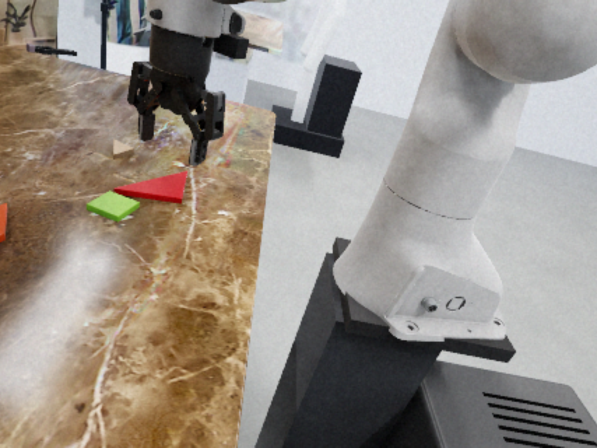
### Estimate the camera's range to pixel (209, 157). Measure in cm. Return JSON.
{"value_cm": 77.6}

### Distance of pixel (376, 345) from the lens? Measure in cm. Return JSON.
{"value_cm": 51.2}

### For this image, determine the depth of pixel (387, 259). Measure in cm. Return JSON.
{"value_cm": 47.1}

### Find the depth of pixel (120, 408). Measure in cm. Return JSON.
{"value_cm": 32.9}

### In terms of distance to the camera, which is greater: pixel (362, 234) or pixel (31, 98)? Return JSON.
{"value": "pixel (31, 98)"}

